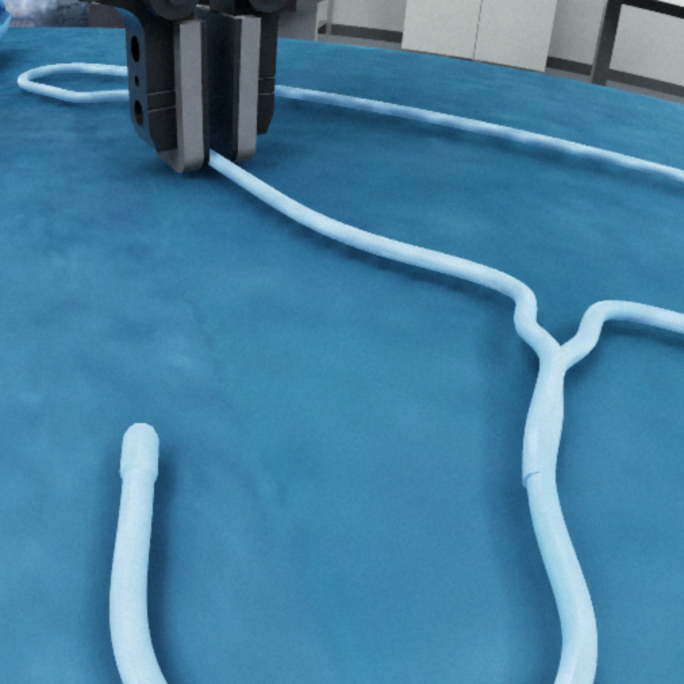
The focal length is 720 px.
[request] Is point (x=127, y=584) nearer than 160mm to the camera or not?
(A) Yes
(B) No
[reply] A
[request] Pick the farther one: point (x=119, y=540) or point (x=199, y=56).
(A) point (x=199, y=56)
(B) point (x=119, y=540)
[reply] A
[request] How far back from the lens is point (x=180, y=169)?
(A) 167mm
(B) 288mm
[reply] A
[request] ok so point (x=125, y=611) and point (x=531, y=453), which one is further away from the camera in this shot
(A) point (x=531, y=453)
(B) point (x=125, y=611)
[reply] A
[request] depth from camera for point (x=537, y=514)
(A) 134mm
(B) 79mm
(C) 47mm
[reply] B
